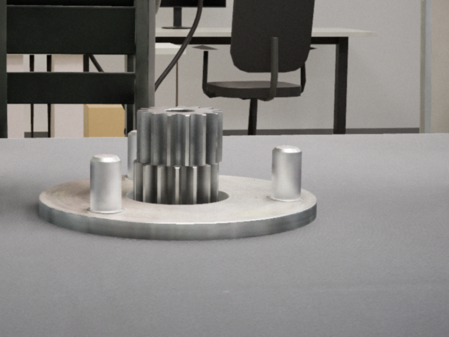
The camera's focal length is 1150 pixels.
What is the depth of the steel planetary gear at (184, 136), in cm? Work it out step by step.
Real size ~ 4.2 cm
Edge pixels: (136, 136), (222, 136)
Size in the image = 222 - 136 = 86 px
Distance from the camera = focal length * real size / size in the image = 1150 * 4.2 / 86 = 56.2 cm
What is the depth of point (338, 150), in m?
0.791
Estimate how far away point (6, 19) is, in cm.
111.8
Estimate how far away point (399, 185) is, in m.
0.651
